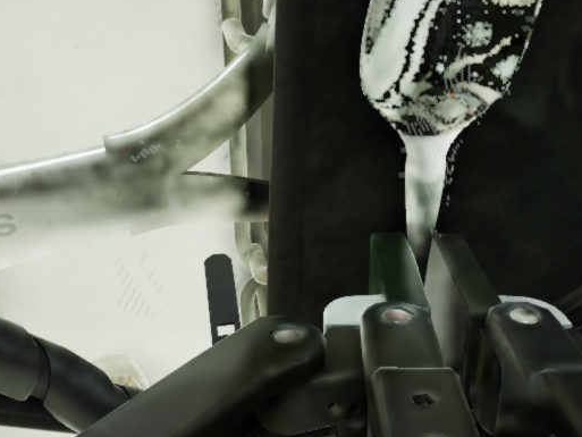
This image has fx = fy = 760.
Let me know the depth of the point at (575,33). Depth: 167 millimetres.
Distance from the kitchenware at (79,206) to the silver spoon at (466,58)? Roughly 89 millimetres.
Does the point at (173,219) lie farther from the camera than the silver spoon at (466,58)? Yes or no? yes
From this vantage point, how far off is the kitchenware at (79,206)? 170 millimetres.
